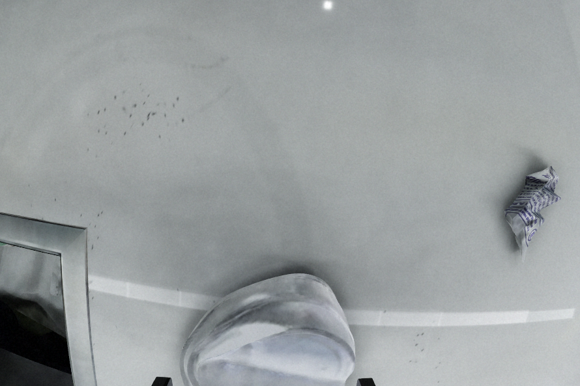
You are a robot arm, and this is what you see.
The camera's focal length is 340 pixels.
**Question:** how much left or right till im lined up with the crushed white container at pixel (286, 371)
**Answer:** 11 millimeters to the right.

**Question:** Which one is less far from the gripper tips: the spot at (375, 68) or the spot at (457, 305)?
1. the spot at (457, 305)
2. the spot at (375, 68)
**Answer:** 1.

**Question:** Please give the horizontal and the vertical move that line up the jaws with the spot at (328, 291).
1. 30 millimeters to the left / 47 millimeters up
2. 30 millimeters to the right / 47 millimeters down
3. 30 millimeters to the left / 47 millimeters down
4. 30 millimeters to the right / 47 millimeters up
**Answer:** 4.

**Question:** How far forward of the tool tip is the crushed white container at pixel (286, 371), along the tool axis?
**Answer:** 7 millimeters.

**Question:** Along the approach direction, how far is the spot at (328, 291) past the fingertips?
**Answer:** 6 millimeters.

